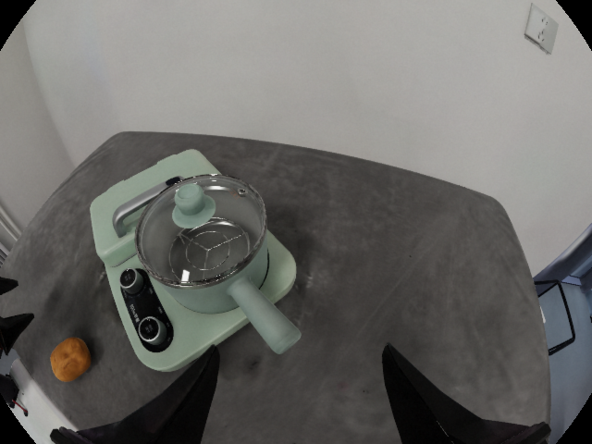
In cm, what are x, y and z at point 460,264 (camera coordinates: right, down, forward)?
(33.4, 8.6, 39.3)

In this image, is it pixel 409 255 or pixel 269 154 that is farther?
pixel 269 154

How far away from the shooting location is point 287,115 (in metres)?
0.559

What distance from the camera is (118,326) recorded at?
27.9 centimetres

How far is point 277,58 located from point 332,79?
134mm

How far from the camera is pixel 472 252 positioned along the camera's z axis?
1.357 ft

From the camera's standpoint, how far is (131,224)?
30.2 cm

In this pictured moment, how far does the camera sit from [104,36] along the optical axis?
400mm

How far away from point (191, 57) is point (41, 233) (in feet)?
2.069

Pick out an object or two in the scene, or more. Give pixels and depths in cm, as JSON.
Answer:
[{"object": "brown potato", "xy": [73, 365], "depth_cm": 19.0}, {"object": "lid", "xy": [204, 249], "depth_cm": 21.0}, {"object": "green small pot", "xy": [217, 299], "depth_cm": 23.4}]

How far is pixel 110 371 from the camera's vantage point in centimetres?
22.9

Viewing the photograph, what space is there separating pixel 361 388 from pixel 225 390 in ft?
0.602

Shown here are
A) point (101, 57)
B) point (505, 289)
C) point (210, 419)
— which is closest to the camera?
point (210, 419)

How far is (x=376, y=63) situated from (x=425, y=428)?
562 millimetres

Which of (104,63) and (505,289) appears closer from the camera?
(505,289)

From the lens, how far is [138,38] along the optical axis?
1.373 ft

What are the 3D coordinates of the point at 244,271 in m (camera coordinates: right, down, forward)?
(-0.051, 0.049, 0.227)

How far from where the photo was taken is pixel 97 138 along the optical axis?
0.751m
